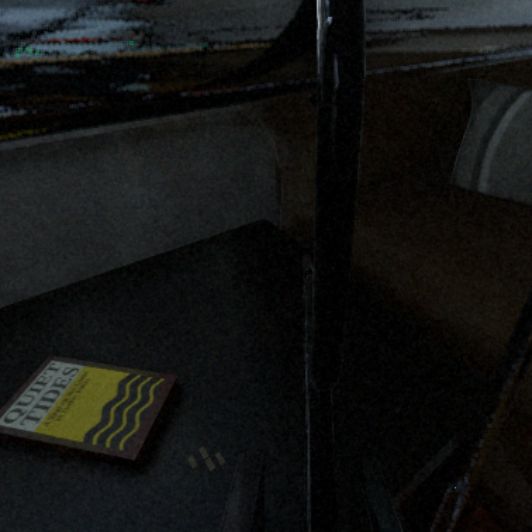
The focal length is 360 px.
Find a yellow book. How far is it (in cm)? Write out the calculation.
Location: (93, 424)
Opposite edges: (70, 455), (90, 361)
Size in pixels = √((90 - 70)² + (455 - 361)²) = 96 px
Real size ≈ 11.3 cm
Depth = focal length × real size / size in pixels = 360 × 11.3 / 96 = 42.4 cm
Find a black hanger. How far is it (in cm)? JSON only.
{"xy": [346, 3], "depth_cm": 4.8}
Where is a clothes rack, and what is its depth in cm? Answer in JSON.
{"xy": [183, 16], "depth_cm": 4.2}
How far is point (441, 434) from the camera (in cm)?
41.4
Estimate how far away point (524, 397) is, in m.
0.552
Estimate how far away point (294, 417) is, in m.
0.433
